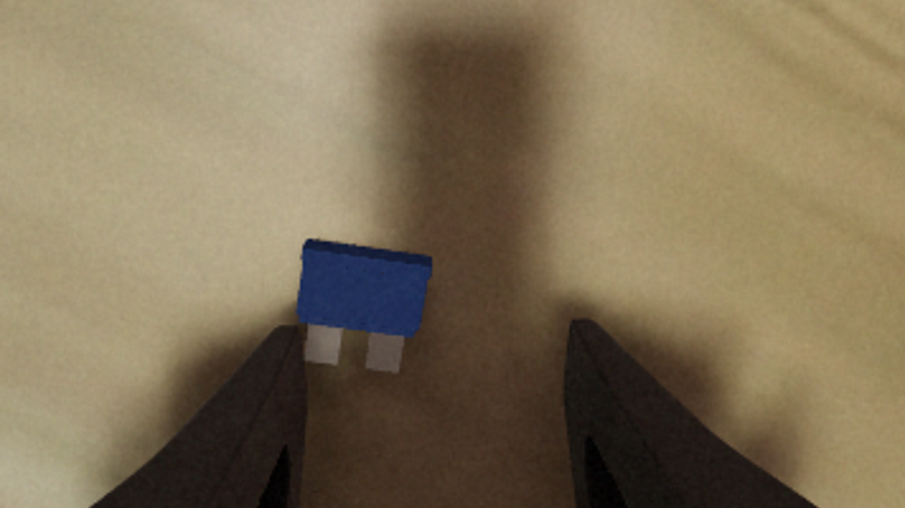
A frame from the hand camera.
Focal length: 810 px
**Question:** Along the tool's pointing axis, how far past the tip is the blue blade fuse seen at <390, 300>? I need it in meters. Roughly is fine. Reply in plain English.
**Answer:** 0.01 meters.

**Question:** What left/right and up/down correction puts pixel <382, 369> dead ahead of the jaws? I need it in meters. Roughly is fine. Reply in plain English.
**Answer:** Move 0.01 meters left and 0.01 meters down to align with pixel <382, 369>.

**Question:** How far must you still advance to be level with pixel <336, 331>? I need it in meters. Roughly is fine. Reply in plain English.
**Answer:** 0.01 meters more.

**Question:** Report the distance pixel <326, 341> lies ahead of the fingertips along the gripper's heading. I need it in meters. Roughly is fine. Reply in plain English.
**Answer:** Something like 0.01 meters.

